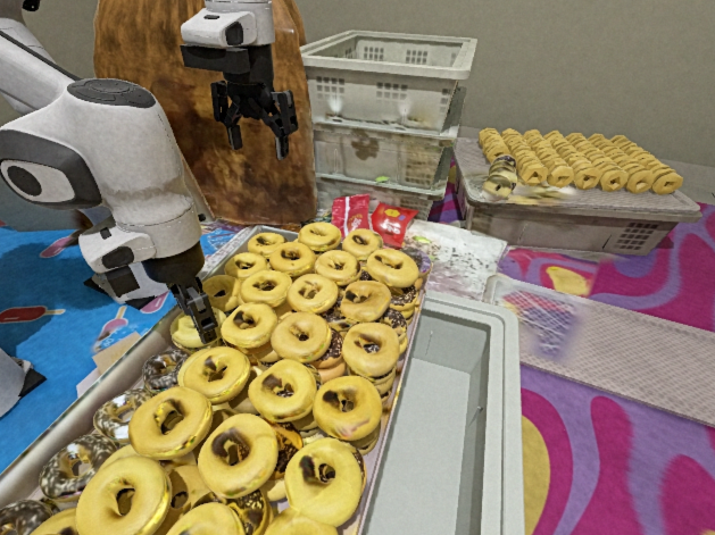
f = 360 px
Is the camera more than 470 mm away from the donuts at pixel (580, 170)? Yes.
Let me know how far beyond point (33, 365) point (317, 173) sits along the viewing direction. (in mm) 400
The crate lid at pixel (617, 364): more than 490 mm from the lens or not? Yes.
